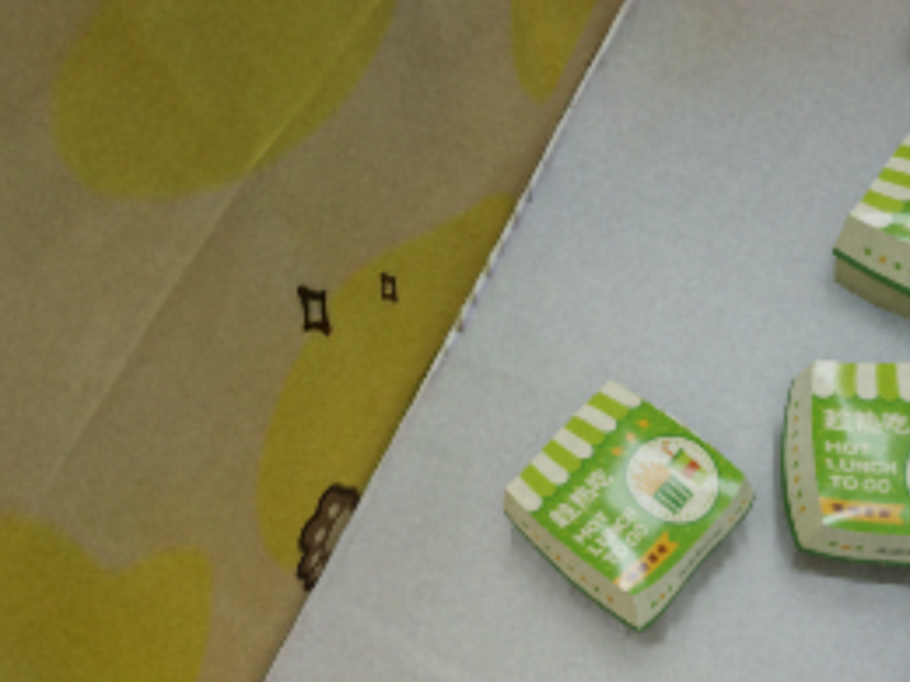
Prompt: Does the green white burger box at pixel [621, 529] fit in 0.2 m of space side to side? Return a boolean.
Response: true

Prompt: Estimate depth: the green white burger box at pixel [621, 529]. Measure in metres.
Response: 0.472

